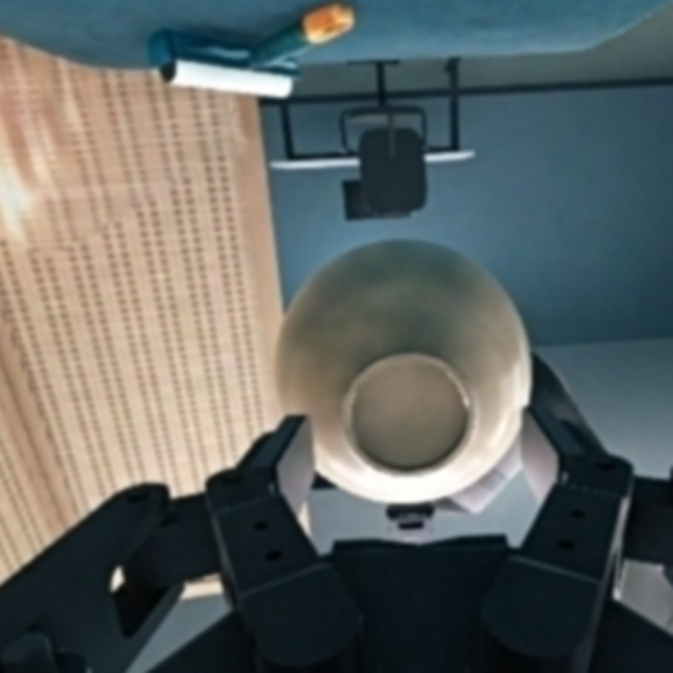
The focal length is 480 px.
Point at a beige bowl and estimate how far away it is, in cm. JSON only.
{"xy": [362, 345], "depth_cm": 17.0}
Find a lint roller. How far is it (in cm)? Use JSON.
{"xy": [212, 58], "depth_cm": 53.0}
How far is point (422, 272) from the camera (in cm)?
18.0
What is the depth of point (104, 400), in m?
0.890
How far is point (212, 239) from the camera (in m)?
0.825
